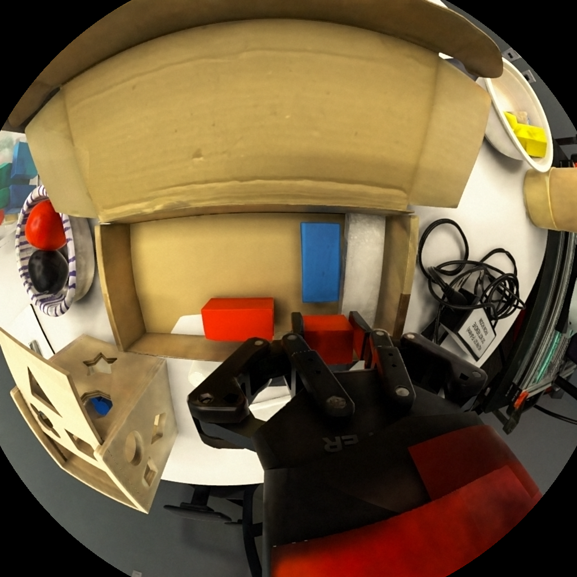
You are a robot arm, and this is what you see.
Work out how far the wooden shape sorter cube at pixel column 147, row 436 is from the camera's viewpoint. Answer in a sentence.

Looking through the camera, the wooden shape sorter cube at pixel column 147, row 436 is about 16.6 centimetres away.

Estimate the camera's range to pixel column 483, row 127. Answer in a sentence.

The z-distance from the camera to pixel column 483, row 127 is 8.0 centimetres.

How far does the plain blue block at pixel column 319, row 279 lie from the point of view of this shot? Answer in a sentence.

The z-distance from the camera to the plain blue block at pixel column 319, row 279 is 16.8 centimetres.

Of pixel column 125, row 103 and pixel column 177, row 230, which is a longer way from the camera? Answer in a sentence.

From the camera's viewpoint, the farther of pixel column 125, row 103 and pixel column 177, row 230 is pixel column 177, row 230.

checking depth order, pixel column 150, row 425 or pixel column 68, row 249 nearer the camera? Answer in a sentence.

Comparing pixel column 150, row 425 and pixel column 68, row 249, the smaller distance from the camera belongs to pixel column 68, row 249.

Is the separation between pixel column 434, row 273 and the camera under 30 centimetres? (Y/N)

Y

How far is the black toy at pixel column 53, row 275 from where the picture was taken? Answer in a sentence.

The distance from the camera to the black toy at pixel column 53, row 275 comes out to 15.2 centimetres.

